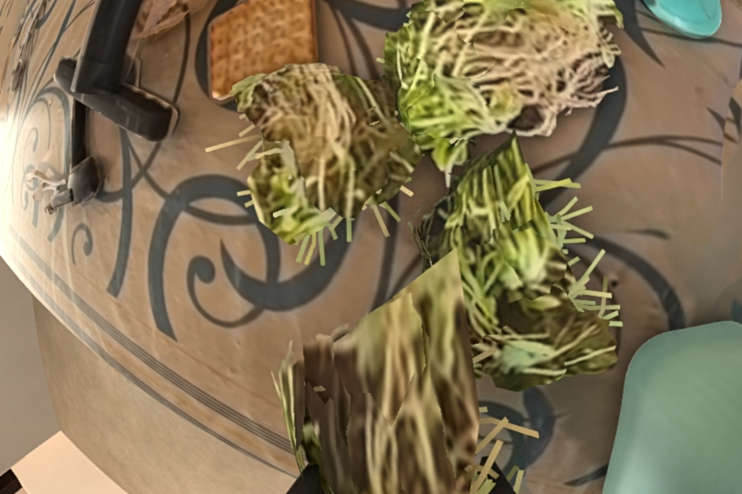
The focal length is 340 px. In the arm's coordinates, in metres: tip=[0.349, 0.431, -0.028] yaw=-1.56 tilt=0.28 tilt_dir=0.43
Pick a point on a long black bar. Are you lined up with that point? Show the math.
Long black bar: pixel (113, 46)
Spot straight below the gripper: (422, 369)
Gap right in the image ~ -0.168 m
Gap up in the image ~ 0.188 m
Image right, in the arm's axes = (cos(yaw), sin(yaw)) = (cos(-1.56), sin(-1.56)) = (0.011, -1.000)
Image up, in the arm's axes = (-sin(yaw), cos(yaw)) = (1.000, 0.011)
Move = gap right * image right + gap up * image up = -0.168 * (0.011, -1.000) + 0.188 * (1.000, 0.011) = (0.186, 0.170) m
Goal = tip + move = (0.349, 0.431) + (0.186, 0.170) = (0.535, 0.601) m
Length of the move = sqrt(0.186**2 + 0.170**2) = 0.252 m
Lined up (within 0.02 m)? 0.252 >= 0.02, so no
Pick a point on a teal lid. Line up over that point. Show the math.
Teal lid: pixel (694, 17)
Spot straight below the gripper: (422, 369)
Gap right in the image ~ 0.150 m
Gap up in the image ~ 0.198 m
Image right, in the arm's axes = (cos(yaw), sin(yaw)) = (cos(-1.56), sin(-1.56)) = (0.011, -1.000)
Image up, in the arm's axes = (-sin(yaw), cos(yaw)) = (1.000, 0.011)
Move = gap right * image right + gap up * image up = 0.150 * (0.011, -1.000) + 0.198 * (1.000, 0.011) = (0.200, -0.148) m
Goal = tip + move = (0.349, 0.431) + (0.200, -0.148) = (0.549, 0.283) m
Length of the move = sqrt(0.200**2 + (-0.148)**2) = 0.249 m
Lined up already (within 0.02 m)? 0.249 >= 0.02, so no
